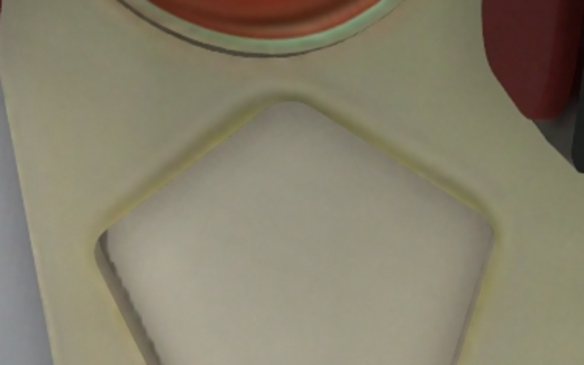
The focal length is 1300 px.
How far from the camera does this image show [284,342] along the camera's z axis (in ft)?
0.75

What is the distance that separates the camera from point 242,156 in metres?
0.21

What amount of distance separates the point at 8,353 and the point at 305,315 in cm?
5.6

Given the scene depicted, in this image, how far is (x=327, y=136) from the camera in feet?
0.69

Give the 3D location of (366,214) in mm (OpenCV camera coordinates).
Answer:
(12, 5, 217)

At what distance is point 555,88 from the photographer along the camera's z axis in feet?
0.44

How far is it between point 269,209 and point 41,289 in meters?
0.04

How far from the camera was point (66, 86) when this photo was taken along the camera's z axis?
0.20 meters

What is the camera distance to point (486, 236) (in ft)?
0.71

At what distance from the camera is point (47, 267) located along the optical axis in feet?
0.71

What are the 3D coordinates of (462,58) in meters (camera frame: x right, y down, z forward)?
(0.026, -0.019, 0.199)

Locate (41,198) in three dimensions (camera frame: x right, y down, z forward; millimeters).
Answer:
(-41, 3, 212)

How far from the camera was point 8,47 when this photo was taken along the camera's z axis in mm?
200

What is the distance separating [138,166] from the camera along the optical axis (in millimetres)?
209

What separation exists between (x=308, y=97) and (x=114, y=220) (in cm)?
3.9
